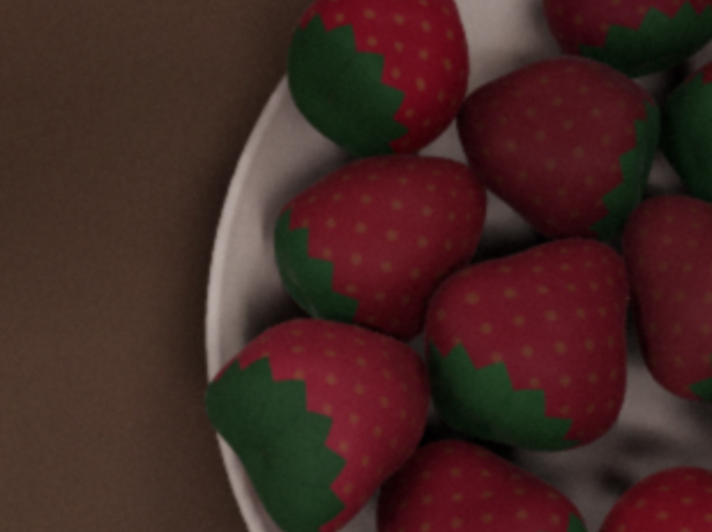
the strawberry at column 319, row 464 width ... 1.3 inches
